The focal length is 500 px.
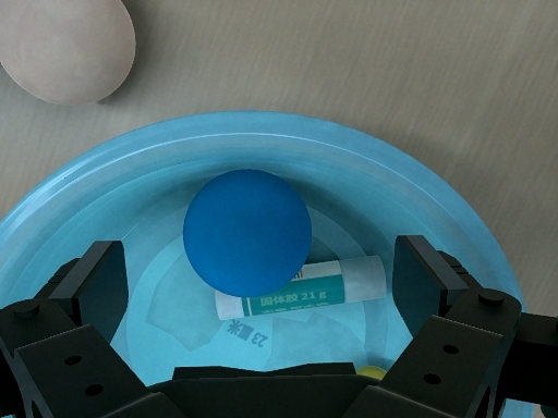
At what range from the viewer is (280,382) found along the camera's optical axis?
0.266 feet

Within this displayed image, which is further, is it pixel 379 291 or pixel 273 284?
pixel 379 291

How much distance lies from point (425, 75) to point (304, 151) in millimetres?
119

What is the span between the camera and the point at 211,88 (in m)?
0.26

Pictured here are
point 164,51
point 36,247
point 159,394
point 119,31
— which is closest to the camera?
point 159,394

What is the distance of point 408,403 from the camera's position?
0.06 metres

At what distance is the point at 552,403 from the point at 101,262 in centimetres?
10.6

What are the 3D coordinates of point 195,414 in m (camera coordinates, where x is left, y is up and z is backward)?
(0.012, -0.030, -0.074)

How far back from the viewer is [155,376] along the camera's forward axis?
28.9 cm

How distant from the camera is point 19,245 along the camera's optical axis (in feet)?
0.61

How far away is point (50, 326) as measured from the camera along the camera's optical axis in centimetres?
9.6

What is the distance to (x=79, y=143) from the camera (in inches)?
10.48

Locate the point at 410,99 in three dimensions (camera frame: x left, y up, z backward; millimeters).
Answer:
(-71, 59, -270)

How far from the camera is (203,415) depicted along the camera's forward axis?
74 millimetres

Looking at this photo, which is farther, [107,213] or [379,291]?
[379,291]

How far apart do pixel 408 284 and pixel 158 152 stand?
3.91 inches

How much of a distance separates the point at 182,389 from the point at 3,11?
0.19 m
